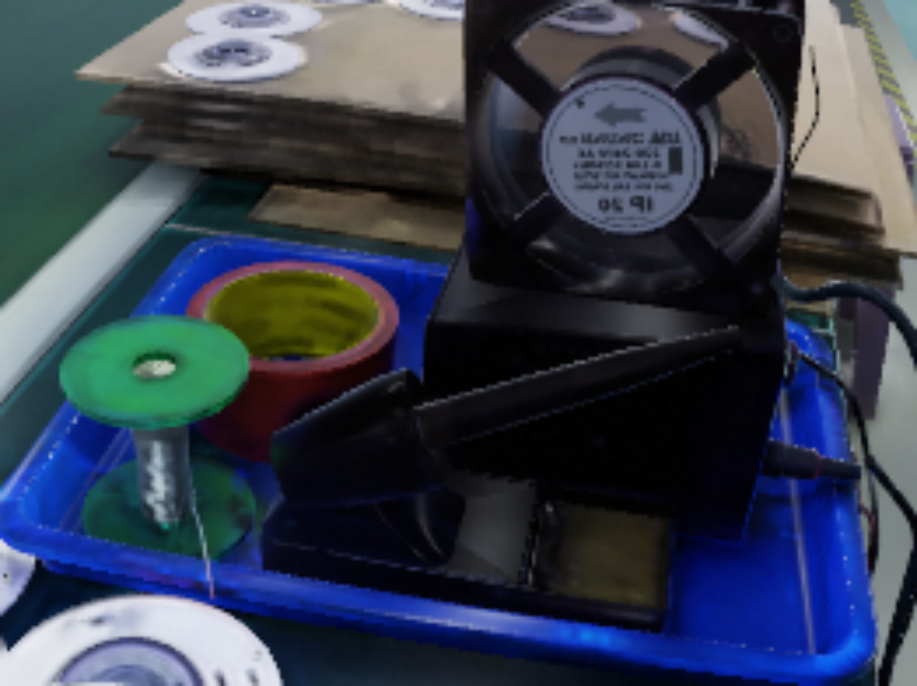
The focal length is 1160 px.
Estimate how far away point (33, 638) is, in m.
0.344
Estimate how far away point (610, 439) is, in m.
0.445
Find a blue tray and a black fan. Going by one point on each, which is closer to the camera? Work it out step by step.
Blue tray: pixel (785, 558), depth: about 46.7 cm
Black fan: pixel (652, 162), depth: about 40.8 cm
Depths: 40.8 < 46.7
Answer: black fan
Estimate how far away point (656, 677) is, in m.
0.406
